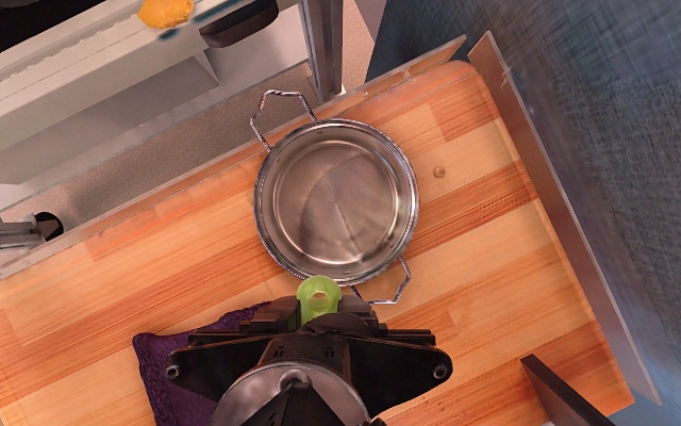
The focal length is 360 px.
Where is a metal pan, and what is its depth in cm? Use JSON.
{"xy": [356, 174], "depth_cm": 24.1}
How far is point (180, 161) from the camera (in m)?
0.757
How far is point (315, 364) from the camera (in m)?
0.086
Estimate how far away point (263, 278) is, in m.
0.244
